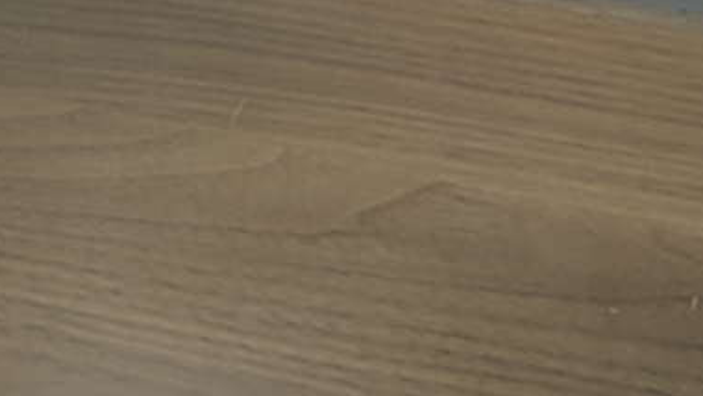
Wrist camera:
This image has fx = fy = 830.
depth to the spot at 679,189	227 millimetres
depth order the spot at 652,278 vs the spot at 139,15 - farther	the spot at 139,15
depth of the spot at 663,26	246 millimetres
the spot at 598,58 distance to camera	245 millimetres
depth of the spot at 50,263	248 millimetres
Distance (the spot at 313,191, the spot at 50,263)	75 millimetres
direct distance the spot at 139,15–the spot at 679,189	171 millimetres
